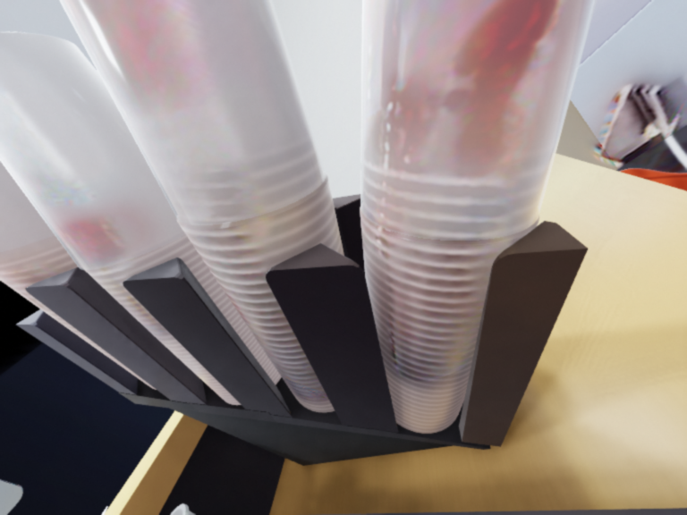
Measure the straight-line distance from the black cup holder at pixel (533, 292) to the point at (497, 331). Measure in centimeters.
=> 2.9
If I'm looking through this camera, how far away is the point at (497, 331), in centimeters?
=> 11.8
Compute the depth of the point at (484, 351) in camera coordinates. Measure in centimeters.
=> 12.9
